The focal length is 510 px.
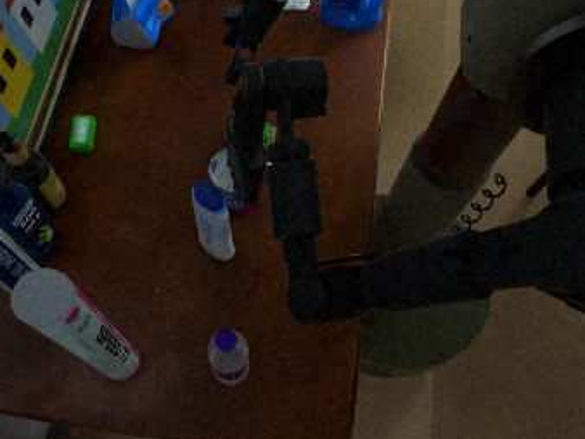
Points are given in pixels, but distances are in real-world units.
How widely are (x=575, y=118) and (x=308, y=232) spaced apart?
302 millimetres

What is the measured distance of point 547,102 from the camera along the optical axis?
54.6 cm

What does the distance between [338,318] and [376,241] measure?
2.031 feet

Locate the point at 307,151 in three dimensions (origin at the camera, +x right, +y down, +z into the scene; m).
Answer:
(0.018, -0.078, 0.658)

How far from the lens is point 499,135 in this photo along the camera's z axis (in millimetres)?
827

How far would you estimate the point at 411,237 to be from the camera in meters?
1.140

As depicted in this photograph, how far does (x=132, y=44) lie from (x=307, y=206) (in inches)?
31.57

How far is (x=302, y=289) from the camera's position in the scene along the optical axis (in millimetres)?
654

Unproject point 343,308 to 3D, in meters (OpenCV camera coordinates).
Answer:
(0.067, 0.122, 0.656)

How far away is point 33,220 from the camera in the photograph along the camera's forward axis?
0.913 meters

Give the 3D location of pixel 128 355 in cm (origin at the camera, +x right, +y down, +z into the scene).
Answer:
(-27.6, 23.5, 83.4)

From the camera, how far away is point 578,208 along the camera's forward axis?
431 mm

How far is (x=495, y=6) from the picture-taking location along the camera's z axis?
0.618 metres

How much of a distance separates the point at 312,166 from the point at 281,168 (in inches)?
1.60

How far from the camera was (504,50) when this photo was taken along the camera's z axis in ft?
2.016

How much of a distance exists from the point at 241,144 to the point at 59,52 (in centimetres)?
64.4

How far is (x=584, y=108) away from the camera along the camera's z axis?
497 millimetres
